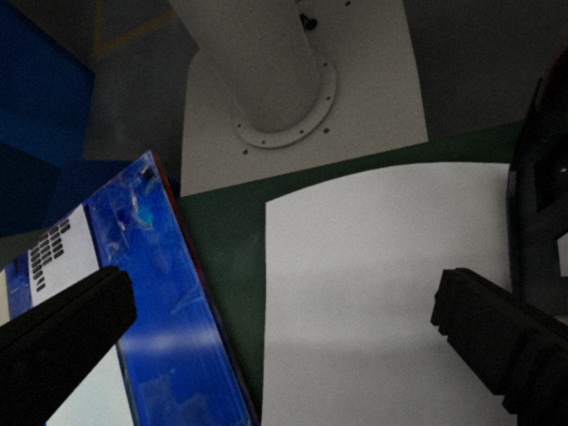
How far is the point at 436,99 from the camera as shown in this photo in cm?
86.4

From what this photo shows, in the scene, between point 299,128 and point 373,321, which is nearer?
point 373,321

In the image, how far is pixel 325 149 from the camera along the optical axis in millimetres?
568

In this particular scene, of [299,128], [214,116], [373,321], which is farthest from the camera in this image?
[214,116]

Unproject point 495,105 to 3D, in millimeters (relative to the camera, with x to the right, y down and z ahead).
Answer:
(591, -281, 794)

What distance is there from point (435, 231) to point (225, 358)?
0.382 ft

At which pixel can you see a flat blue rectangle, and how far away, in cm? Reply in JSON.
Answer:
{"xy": [187, 336], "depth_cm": 13.6}

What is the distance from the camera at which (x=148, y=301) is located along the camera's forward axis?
0.502ft

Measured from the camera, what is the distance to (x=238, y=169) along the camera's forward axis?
24.83 inches

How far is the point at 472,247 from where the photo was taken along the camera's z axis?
105mm

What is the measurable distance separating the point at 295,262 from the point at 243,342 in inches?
2.03

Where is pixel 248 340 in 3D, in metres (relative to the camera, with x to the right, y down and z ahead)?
(-0.019, 0.070, 0.132)

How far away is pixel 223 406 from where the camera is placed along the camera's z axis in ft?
0.380

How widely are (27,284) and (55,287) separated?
3.9cm

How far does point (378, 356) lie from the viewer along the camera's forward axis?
0.325 ft

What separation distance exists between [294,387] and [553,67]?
0.462 feet

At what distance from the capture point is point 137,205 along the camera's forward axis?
18.4cm

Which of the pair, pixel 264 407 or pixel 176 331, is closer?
pixel 264 407
